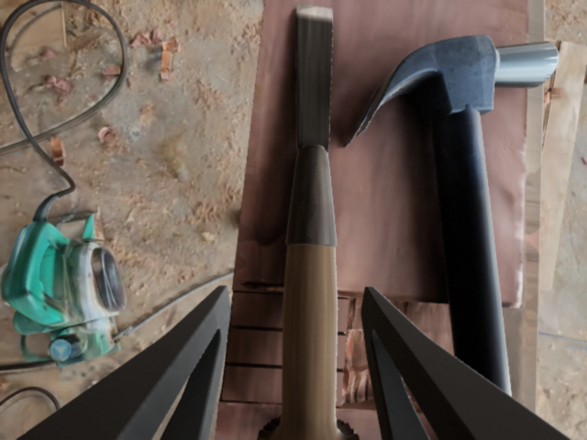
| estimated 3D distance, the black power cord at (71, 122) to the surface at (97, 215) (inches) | 8 |
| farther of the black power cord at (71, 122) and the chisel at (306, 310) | black power cord |
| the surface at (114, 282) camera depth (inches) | 21 |
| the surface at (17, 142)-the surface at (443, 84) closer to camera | surface at (443, 84) |
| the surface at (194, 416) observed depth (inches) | 3 |
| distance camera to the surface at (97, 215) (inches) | 22 |
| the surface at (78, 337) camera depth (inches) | 20 |
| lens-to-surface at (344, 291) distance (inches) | 6 |
